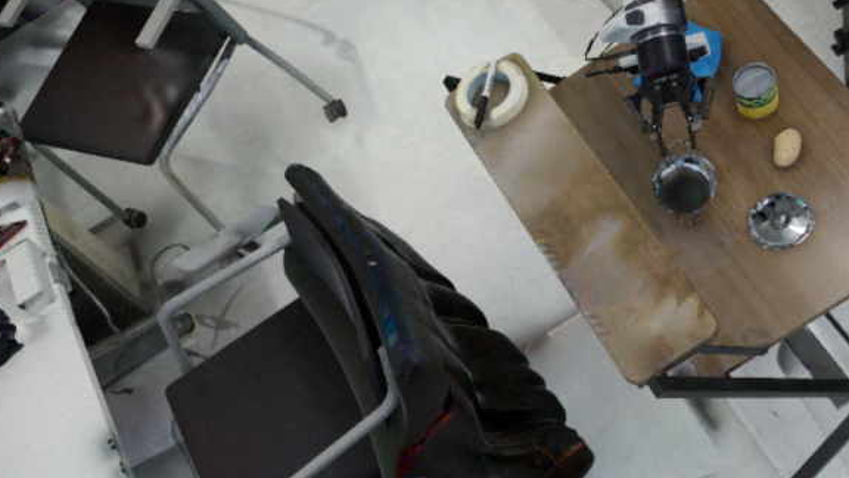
The breadth of the pot lid at [765, 223] is about 0.1 m.
A string stretched from the pot lid at [765, 223] to the cream tape roll at [510, 101] would measure 0.4 m.
Looking through the camera, the cream tape roll at [510, 101] is about 1.8 m away.
The camera's distance to the pot lid at [765, 223] comes out to 1.7 m.
The estimated depth of the silver pot at [687, 173] from the camera is 1.7 m.
